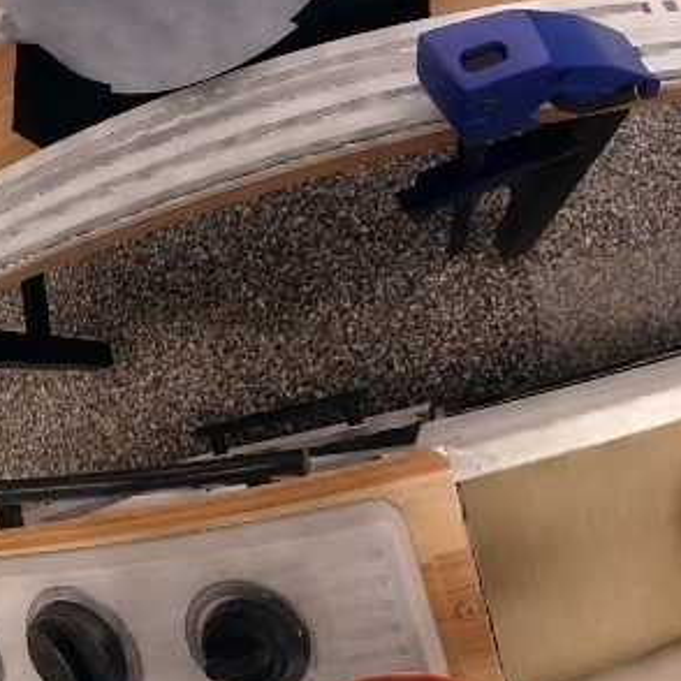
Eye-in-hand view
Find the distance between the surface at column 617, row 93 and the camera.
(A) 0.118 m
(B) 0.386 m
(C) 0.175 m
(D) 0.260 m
C
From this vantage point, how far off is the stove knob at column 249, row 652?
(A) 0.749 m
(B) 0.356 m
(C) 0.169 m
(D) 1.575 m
C
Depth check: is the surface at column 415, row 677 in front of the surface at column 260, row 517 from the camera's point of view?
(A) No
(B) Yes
B
